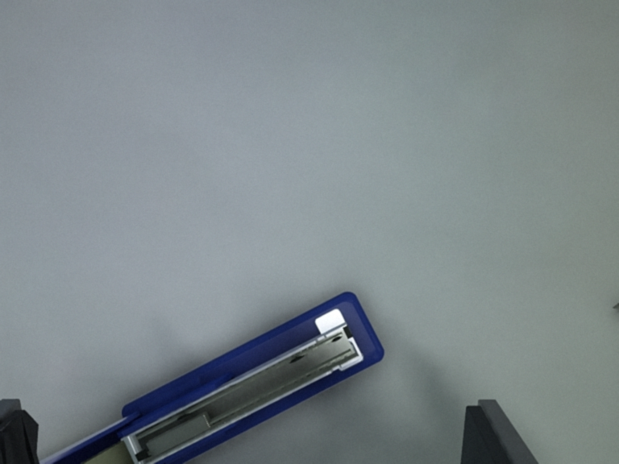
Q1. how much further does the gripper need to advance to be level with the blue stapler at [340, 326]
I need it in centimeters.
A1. 9.9 centimeters.

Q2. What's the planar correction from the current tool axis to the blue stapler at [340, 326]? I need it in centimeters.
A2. 2.7 centimeters to the right; 2.1 centimeters down.

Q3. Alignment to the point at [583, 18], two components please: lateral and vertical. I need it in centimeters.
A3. 15.0 centimeters to the right; 10.8 centimeters up.

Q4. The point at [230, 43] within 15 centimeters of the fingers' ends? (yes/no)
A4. No.

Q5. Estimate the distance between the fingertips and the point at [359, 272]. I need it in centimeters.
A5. 14.1 centimeters.

